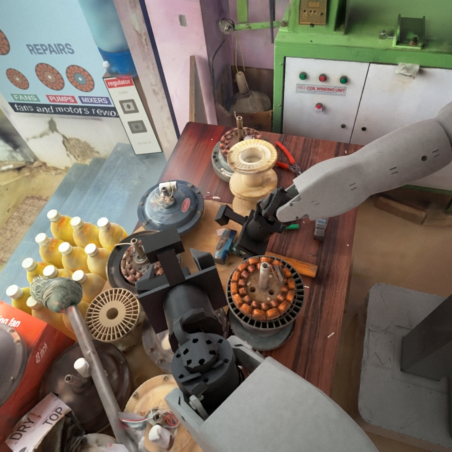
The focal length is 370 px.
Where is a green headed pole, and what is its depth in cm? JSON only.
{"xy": [54, 298], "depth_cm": 79.7}
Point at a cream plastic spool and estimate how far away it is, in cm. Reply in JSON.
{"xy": [254, 185], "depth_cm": 93.4}
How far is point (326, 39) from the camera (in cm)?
128.7
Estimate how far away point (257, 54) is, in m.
1.88
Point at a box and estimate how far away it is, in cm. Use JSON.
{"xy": [57, 435], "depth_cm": 69.3}
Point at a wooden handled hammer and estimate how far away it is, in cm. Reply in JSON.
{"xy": [220, 257], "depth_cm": 92.5}
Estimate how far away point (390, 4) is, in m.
1.38
